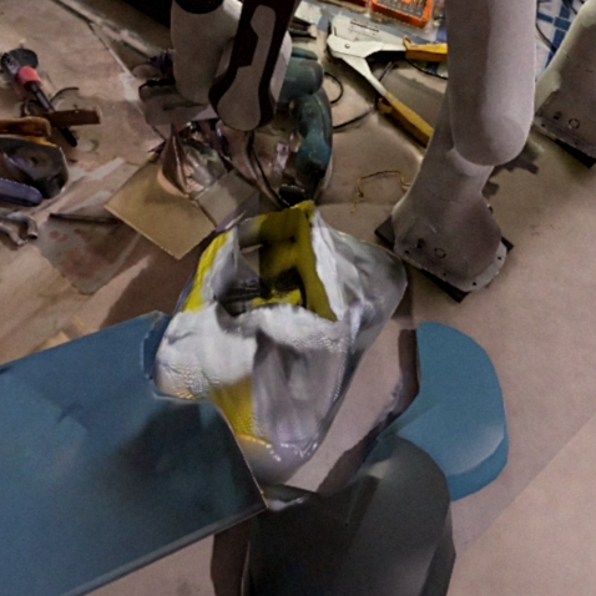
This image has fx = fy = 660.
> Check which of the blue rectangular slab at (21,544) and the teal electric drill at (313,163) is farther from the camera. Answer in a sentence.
The teal electric drill is further.
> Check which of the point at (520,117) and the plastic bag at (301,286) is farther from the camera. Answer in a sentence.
The plastic bag at (301,286) is further.
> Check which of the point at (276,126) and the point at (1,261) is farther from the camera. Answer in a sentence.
The point at (276,126) is further.
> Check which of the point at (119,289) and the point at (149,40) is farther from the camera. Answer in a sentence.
The point at (149,40) is further.
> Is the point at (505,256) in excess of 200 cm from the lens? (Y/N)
N
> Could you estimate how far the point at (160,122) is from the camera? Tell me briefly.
Roughly 118.2 cm.
